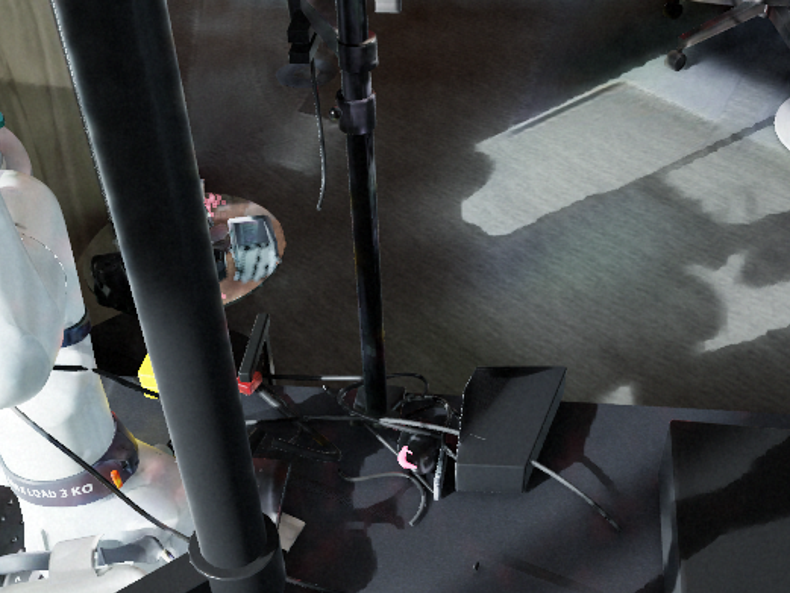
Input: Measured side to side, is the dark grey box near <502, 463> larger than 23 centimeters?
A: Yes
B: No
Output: B: No
